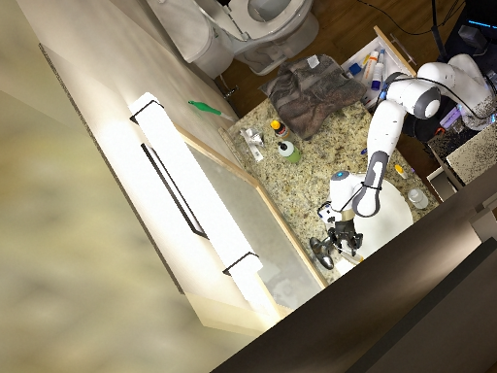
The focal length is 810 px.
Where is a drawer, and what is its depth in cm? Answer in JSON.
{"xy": [399, 66], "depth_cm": 352.0}
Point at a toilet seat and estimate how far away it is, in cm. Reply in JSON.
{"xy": [251, 28], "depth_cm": 422.0}
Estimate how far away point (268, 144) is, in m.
3.570
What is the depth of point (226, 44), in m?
4.094
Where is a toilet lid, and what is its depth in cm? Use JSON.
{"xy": [219, 13], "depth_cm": 418.5}
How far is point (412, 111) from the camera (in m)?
2.778
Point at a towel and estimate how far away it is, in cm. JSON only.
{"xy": [307, 97], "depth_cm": 349.7}
